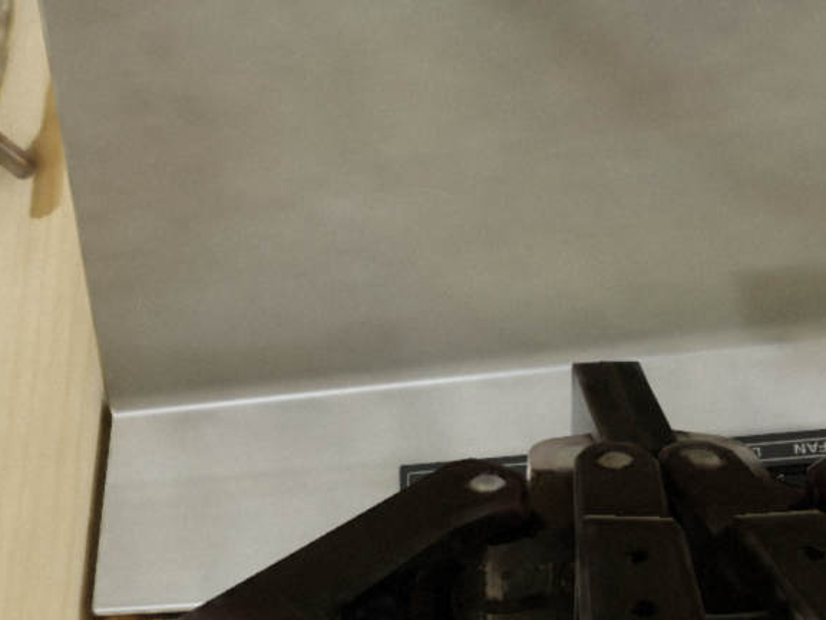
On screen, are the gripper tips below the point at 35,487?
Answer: no
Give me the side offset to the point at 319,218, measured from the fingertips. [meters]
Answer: left by 0.06 m
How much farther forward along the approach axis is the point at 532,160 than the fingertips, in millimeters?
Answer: 53 mm
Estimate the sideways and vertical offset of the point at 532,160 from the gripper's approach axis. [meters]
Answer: left by 0.01 m and up by 0.04 m
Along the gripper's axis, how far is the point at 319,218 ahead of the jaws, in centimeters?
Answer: 7 cm
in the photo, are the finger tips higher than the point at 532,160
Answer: no
